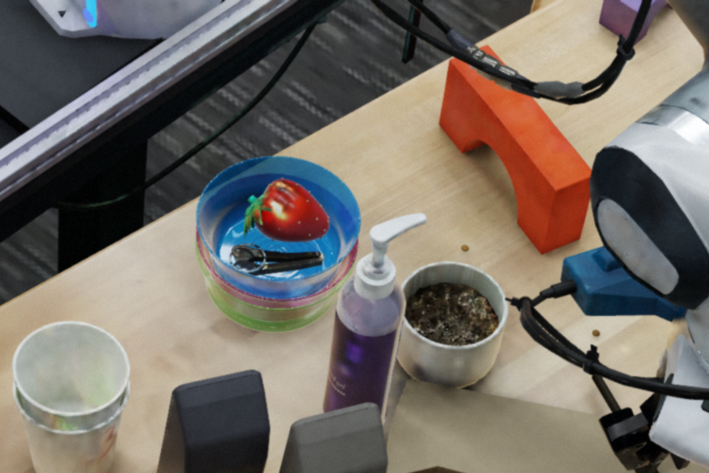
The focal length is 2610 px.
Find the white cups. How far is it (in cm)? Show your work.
Location: (73, 374)
Edge pixels: (20, 392), (127, 356)
Apparent size = √((127 − 20)² + (392 − 356)²) = 113 px
Real size ≈ 7.8 cm
Distance from the camera = focal length × real size / apparent size = 2610 × 7.8 / 113 = 180.2 cm
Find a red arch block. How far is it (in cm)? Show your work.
Location: (486, 116)
Edge pixels: (449, 63), (581, 231)
Apparent size = √((581 − 449)² + (231 − 63)²) = 214 px
Real size ≈ 16.5 cm
Distance from the camera = focal length × real size / apparent size = 2610 × 16.5 / 214 = 201.2 cm
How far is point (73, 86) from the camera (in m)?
2.084
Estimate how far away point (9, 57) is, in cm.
209.8
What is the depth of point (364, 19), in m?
3.462
